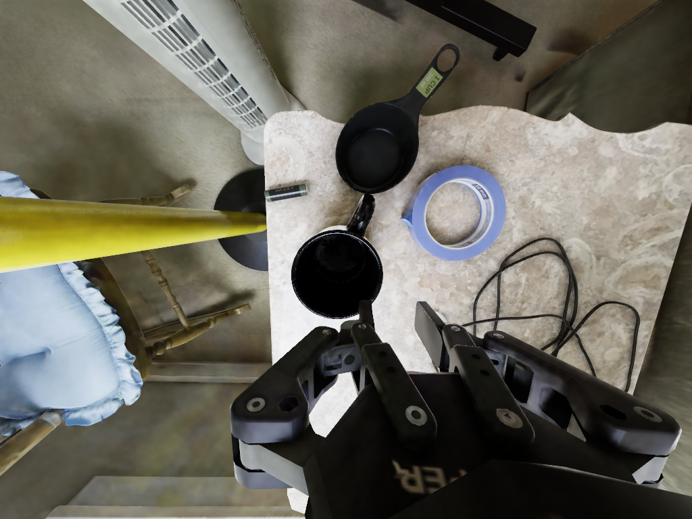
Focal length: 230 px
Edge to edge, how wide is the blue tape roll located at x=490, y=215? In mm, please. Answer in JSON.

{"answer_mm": 110}

